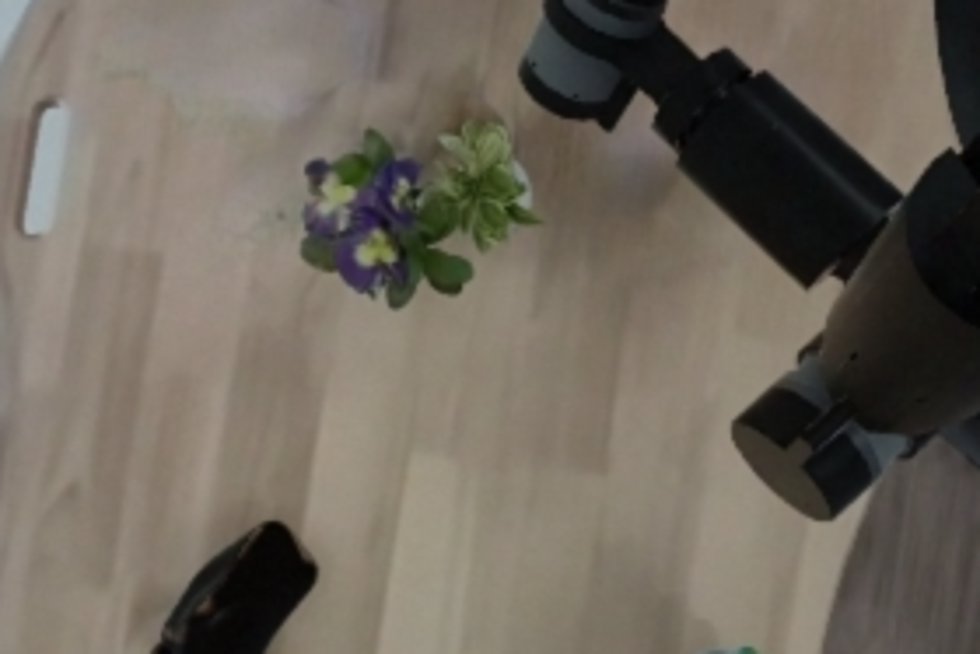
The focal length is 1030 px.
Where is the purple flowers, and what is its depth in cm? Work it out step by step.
Pixel: (383, 239)
Edges: (304, 169), (461, 286)
Size in the image = sqrt((461 - 304)**2 + (286 - 169)**2) = 196 px
Real size ~ 13.7 cm
Distance from the camera = focal length * real size / size in the image = 1030 * 13.7 / 196 = 72.0 cm
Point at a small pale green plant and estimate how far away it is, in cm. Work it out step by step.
Pixel: (481, 166)
Edges: (445, 133), (497, 244)
Size in the image = sqrt((497 - 445)**2 + (244 - 133)**2) = 123 px
Real size ~ 9.3 cm
Distance from the camera = focal length * real size / size in the image = 1030 * 9.3 / 123 = 77.9 cm
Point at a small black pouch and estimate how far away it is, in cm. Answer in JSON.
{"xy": [239, 582], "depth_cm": 76.3}
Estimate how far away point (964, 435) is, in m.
1.264
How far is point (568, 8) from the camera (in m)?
0.596
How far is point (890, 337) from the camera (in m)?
0.407
